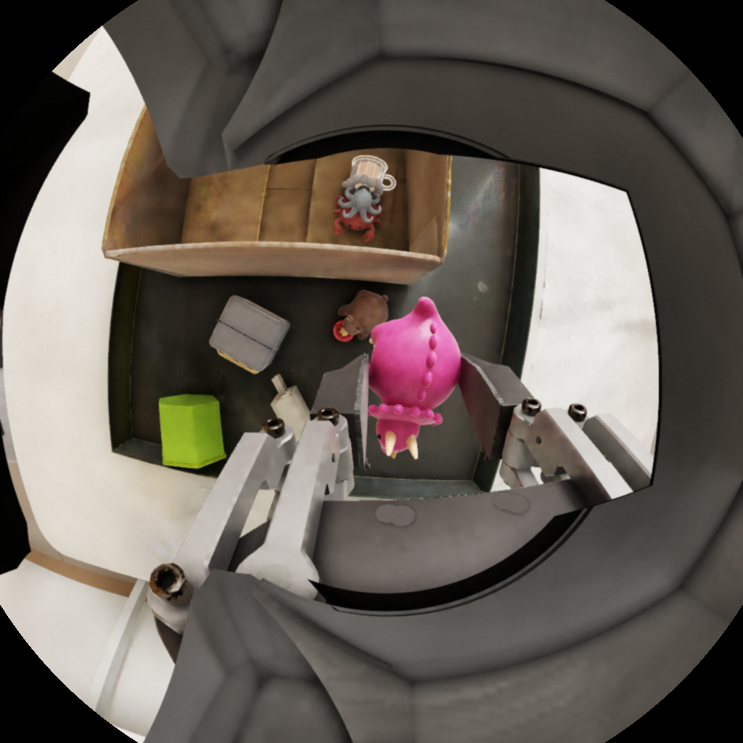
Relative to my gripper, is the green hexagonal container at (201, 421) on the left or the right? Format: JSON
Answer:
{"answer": "left"}
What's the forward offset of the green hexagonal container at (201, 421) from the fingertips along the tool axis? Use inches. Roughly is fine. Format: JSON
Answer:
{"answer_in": 1}
